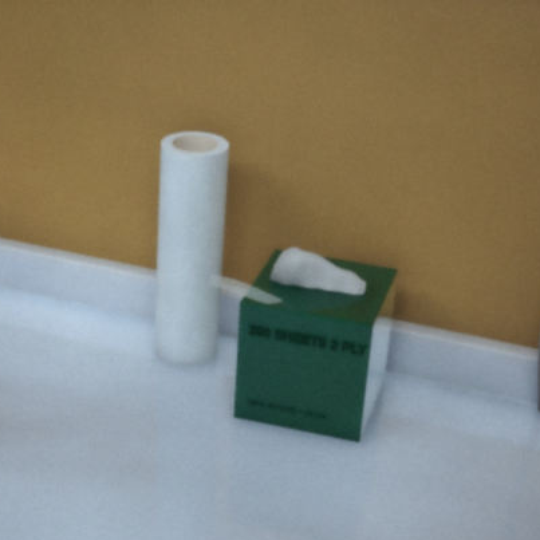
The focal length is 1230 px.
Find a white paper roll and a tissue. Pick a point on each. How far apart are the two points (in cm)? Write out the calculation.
White paper roll: pixel (190, 209), depth ≈ 108.8 cm
Tissue: pixel (306, 264), depth ≈ 105.5 cm
Gap across the image ≈ 11.2 cm
Depth gap = 108.8 − 105.5 = 3.3 cm
Distance = √(gap across the image² + depth gap²) = √(11.2² + 3.3²) = 11.7 cm
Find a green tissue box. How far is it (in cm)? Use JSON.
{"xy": [345, 343], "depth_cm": 102.2}
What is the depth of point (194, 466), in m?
1.03
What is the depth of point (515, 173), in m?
1.05
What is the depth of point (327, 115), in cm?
109.5
